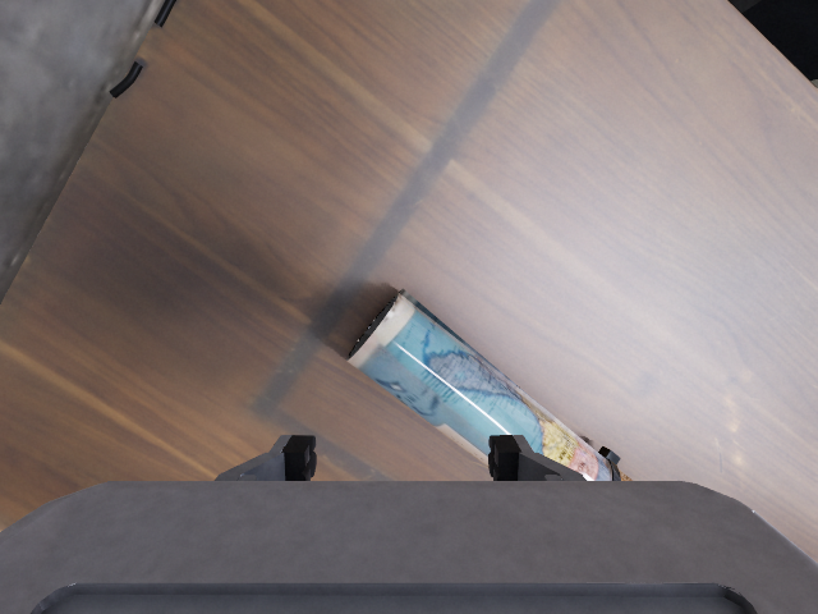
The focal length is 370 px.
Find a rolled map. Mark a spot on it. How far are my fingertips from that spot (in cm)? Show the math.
Where the fingertips would meet: at (402, 448), depth ≈ 16.8 cm
Rolled map: at (399, 365), depth ≈ 26.3 cm
Forward = object depth - fingertip depth = 26.3 - 16.8 = 9.5 cm
Right of the fingertips ≈ -0.4 cm
Down from the fingertips ≈ -2.3 cm
Total distance = √(forward² + right² + down²) = √(9.5² + (-0.4)² + (-2.3)²) = 9.8 cm
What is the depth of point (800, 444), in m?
0.35
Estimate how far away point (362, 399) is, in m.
0.33
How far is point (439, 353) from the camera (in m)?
0.27
